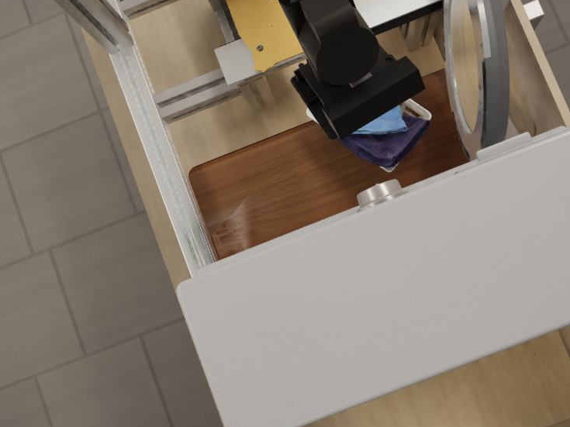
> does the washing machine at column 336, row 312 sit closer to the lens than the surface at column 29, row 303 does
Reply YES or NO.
YES
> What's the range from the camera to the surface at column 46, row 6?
The depth is 6.9 ft.
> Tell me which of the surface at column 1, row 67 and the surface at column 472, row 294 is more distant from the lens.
The surface at column 1, row 67 is further.
